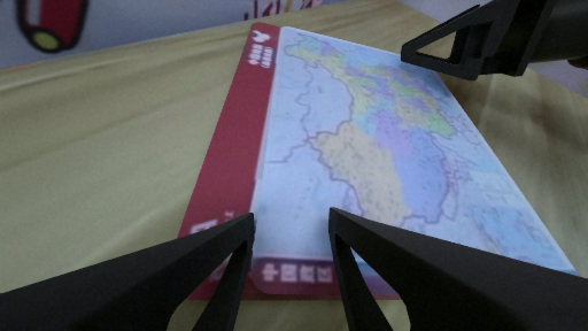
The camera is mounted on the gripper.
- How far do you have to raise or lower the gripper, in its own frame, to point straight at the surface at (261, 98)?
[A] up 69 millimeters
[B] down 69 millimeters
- [A] up 69 millimeters
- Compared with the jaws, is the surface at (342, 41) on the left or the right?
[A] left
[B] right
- [B] right
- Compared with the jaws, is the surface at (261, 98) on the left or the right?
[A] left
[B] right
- [A] left
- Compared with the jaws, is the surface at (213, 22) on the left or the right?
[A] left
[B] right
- [A] left
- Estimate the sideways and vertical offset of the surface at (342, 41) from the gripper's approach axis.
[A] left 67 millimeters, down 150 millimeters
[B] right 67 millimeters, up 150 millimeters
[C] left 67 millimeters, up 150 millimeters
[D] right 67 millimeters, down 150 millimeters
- [B] right 67 millimeters, up 150 millimeters
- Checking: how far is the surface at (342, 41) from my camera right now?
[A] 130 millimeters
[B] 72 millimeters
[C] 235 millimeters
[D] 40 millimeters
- [C] 235 millimeters
